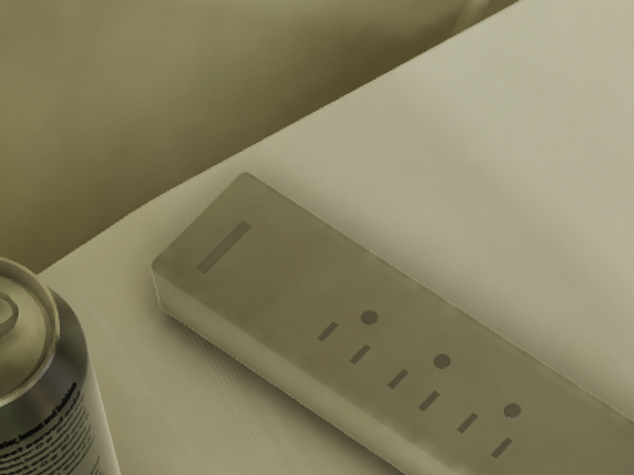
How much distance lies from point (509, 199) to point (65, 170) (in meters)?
0.140

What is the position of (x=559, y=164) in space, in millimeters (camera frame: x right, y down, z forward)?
(77, -23, 1761)

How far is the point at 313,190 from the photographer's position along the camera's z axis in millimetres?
1765

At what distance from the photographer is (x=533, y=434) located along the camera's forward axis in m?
1.671

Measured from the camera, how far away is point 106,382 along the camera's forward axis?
173.2cm

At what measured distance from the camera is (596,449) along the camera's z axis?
166.5 centimetres

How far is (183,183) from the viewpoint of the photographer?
1.773 meters

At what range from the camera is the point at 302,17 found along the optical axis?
5.858 feet

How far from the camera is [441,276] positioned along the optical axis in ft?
5.713

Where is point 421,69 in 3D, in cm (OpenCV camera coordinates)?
(3.4, -5.4, 178.8)

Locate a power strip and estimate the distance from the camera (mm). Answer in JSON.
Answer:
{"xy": [524, 454], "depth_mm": 1667}

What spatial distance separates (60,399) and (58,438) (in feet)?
0.043

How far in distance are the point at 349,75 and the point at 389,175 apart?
2.74 inches

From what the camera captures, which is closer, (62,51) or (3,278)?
(3,278)

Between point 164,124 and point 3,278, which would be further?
point 164,124

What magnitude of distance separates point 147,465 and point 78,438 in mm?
101

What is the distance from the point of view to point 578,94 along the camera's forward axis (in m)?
1.776
